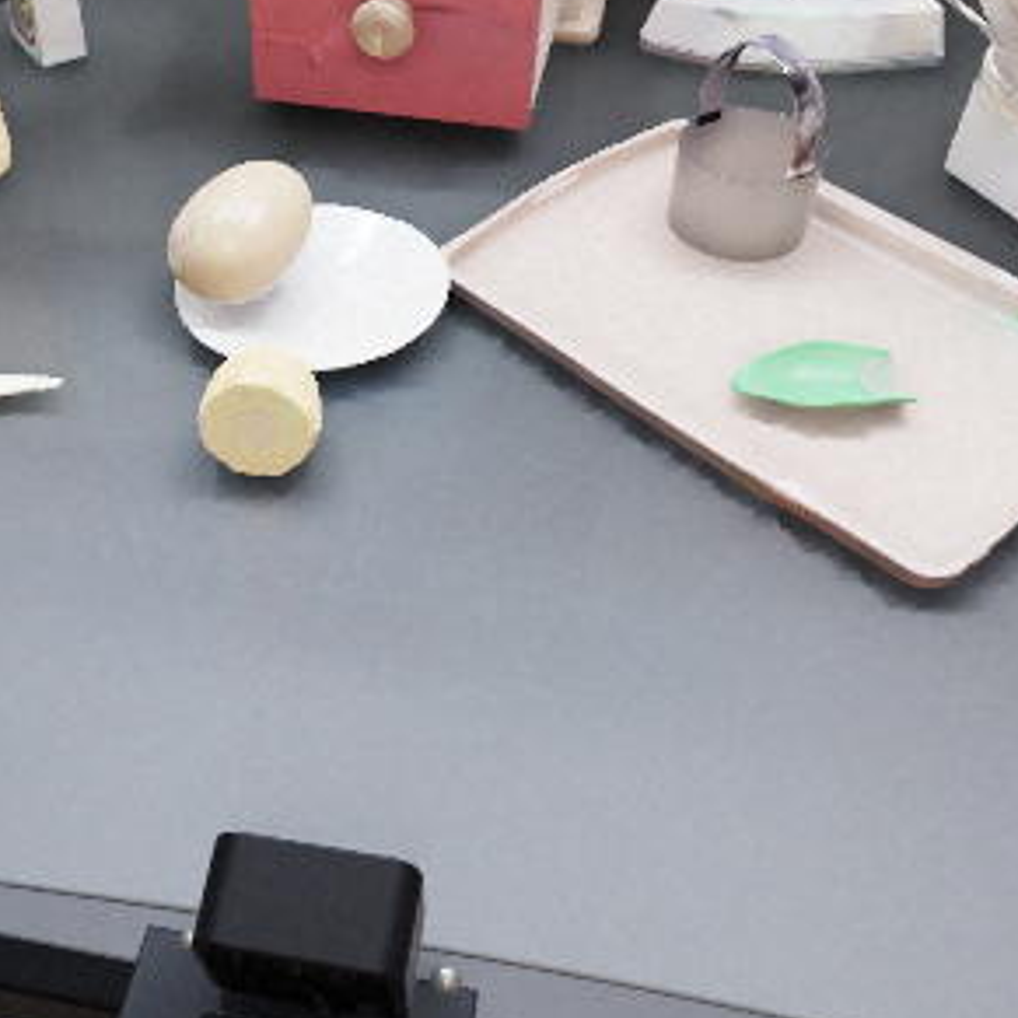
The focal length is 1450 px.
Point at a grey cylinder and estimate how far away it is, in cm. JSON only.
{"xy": [760, 211], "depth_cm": 52.6}
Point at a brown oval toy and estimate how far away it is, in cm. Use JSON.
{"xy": [239, 264], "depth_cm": 49.5}
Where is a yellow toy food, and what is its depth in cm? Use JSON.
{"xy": [253, 390], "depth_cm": 44.3}
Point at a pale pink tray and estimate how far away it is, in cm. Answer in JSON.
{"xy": [543, 257], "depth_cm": 54.7}
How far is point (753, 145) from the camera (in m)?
0.565
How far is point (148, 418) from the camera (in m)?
0.487
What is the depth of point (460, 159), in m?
0.600
